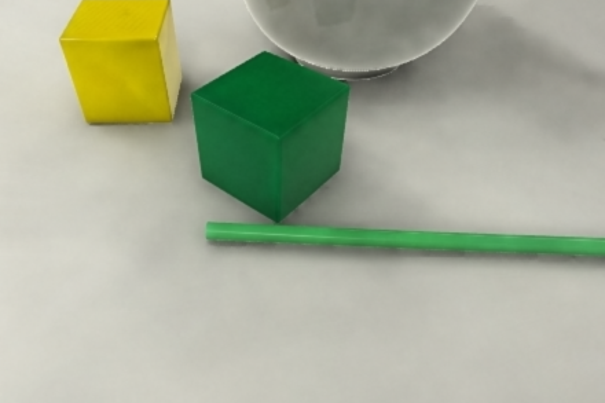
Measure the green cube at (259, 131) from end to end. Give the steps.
Real size ≈ 7.7 cm
Edges: (191, 103), (340, 165)
Apparent size = √((340 - 191)² + (165 - 103)²) = 161 px
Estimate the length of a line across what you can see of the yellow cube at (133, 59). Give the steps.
Real size ≈ 6.4 cm
Edges: (64, 59), (178, 59)
Apparent size = 178 - 64 = 114 px
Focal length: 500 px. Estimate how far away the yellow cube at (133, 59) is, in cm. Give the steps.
Distance from the camera = focal length × real size / apparent size = 500 × 6.4 / 114 = 28.1 cm
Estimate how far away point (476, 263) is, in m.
0.210
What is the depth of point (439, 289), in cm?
20.1
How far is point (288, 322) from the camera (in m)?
0.191
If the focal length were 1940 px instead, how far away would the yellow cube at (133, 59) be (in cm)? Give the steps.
Distance from the camera = focal length × real size / apparent size = 1940 × 6.4 / 114 = 108.9 cm
